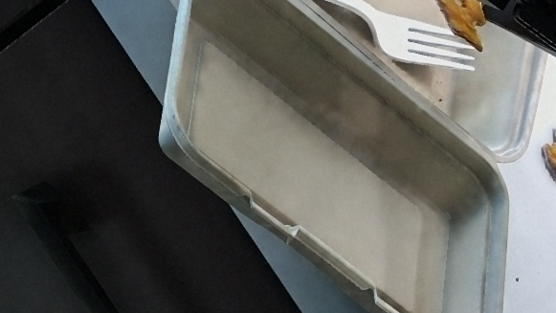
the white plastic fork at (386, 27) range from camera: 7.9 feet
camera range to the spot at (159, 122): 7.6 feet
the spot at (196, 140) depth (from camera): 7.3 feet
